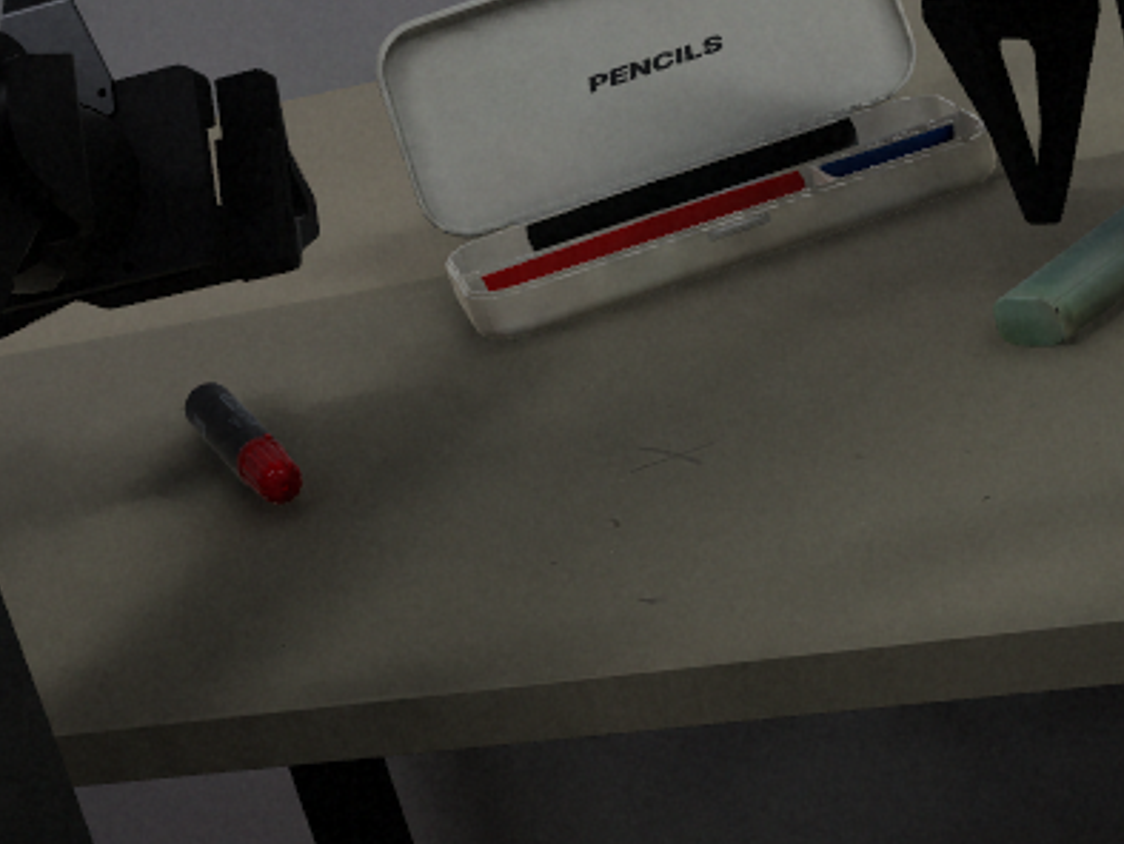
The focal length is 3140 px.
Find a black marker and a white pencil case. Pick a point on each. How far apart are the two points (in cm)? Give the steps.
Black marker: pixel (221, 429), depth ~ 108.3 cm
White pencil case: pixel (660, 61), depth ~ 122.5 cm
Offset across the image ~ 21.7 cm
Depth offset = 122.5 - 108.3 = 14.2 cm
Total distance = sqrt(offset across the image**2 + depth offset**2) = sqrt(21.7**2 + 14.2**2) = 25.9 cm
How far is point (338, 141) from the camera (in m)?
1.561
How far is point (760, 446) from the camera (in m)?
0.946
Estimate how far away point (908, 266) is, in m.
1.070
